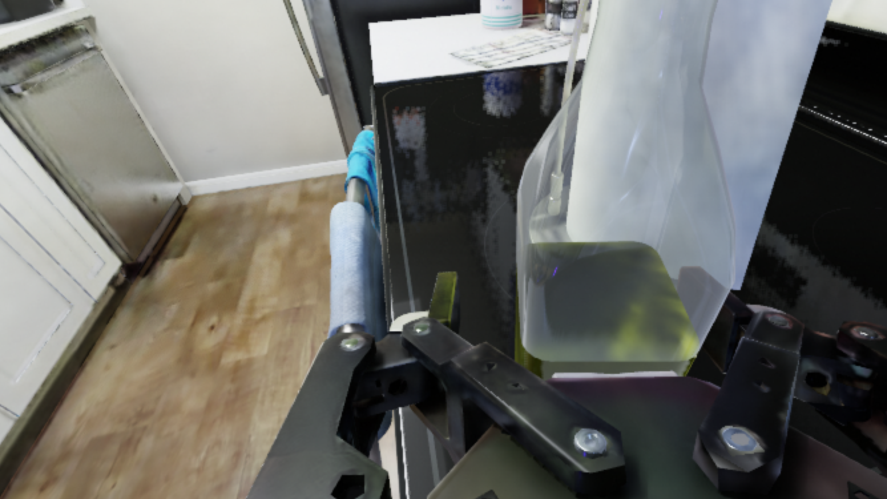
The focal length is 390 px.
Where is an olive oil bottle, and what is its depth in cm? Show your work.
Position in the image: (607, 193)
Edges: (538, 142), (719, 146)
Size in pixels = √((719 − 538)² + (146 − 142)²) = 181 px
Actual size ≈ 4.4 cm
Depth = focal length × actual size ÷ size in pixels = 390 × 4.4 ÷ 181 = 9.5 cm
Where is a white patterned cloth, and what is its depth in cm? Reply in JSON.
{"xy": [484, 51], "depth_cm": 84.7}
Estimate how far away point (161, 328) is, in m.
1.466
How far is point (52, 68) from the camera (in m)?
1.328
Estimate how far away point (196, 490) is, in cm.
104.0
